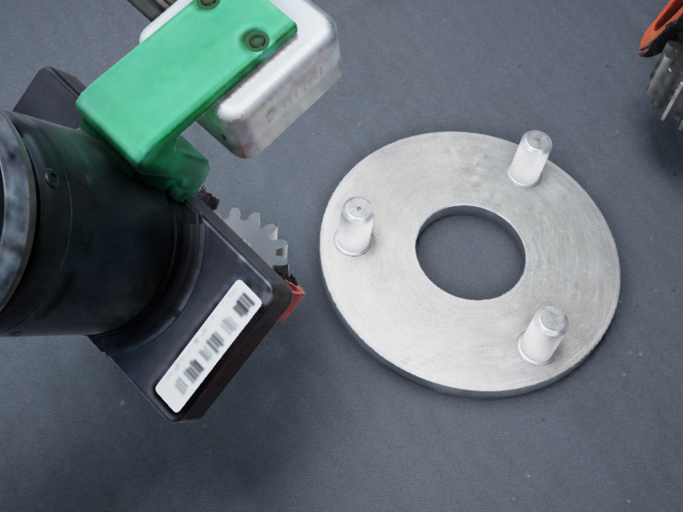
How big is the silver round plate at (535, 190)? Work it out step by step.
Real size ≈ 13.7 cm
Edge pixels: (319, 266), (619, 262)
Size in pixels = √((619 - 319)² + (266 - 262)²) = 300 px
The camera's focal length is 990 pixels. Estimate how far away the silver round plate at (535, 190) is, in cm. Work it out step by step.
Distance = focal length × real size / size in pixels = 990 × 13.7 / 300 = 45.2 cm
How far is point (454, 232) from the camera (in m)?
0.463
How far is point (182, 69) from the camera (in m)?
0.260
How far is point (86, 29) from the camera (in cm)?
50.8
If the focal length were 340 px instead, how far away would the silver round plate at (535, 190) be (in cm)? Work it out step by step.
Distance = focal length × real size / size in pixels = 340 × 13.7 / 300 = 15.5 cm
